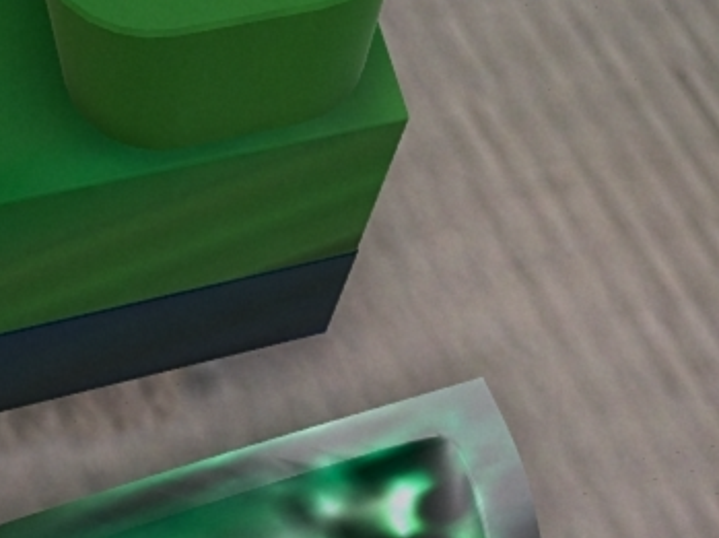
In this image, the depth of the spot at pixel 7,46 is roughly 4.1 in.
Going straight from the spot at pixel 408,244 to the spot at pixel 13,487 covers 2.7 in.
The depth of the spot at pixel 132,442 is 6.6 in.
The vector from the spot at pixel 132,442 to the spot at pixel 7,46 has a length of 3.1 in.
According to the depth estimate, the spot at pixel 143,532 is 6.3 in from the camera.
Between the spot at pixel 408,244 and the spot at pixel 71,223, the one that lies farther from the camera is the spot at pixel 408,244.
